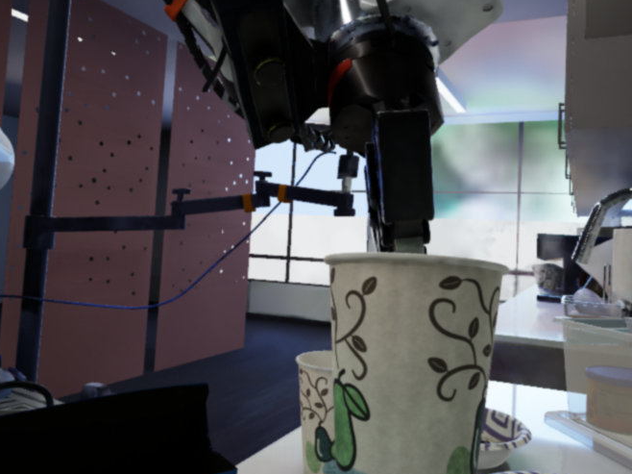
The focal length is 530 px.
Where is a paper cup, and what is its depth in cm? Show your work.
Position in the image: (431, 411)
Opposite edges: (332, 370), (489, 370)
Apparent size = 489 - 332 = 157 px
True size ~ 6.9 cm
Depth = focal length * true size / apparent size = 530 * 6.9 / 157 = 23.3 cm
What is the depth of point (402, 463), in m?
0.213
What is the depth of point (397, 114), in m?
0.273
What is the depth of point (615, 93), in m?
1.613
